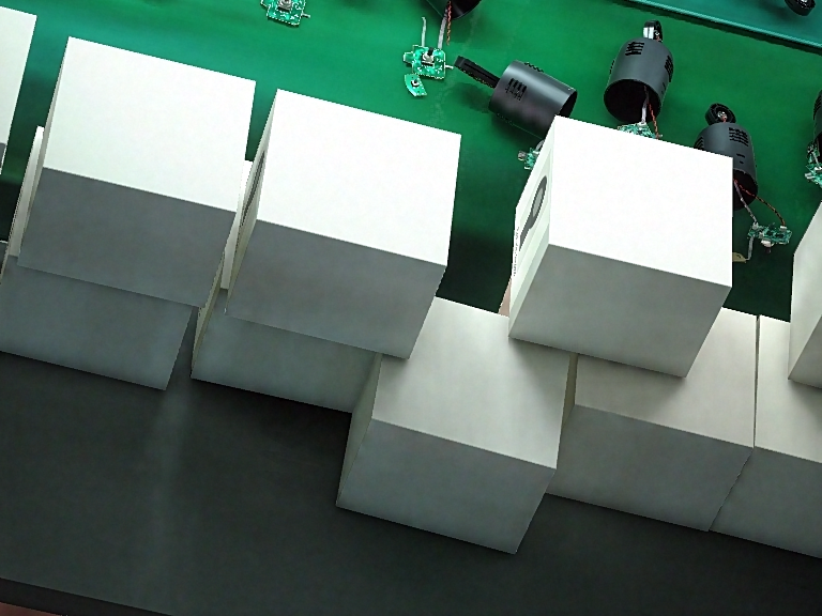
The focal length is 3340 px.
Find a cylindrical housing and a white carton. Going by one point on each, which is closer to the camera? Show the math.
Cylindrical housing: at (453, 11), depth ~ 321.0 cm
White carton: at (178, 140), depth ~ 266.3 cm
Depths: 266.3 < 321.0
Answer: white carton
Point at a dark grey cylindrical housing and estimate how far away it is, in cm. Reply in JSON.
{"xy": [515, 102], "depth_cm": 309.7}
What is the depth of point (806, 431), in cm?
280.4
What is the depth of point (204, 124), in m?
2.682
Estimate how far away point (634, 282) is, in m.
2.724
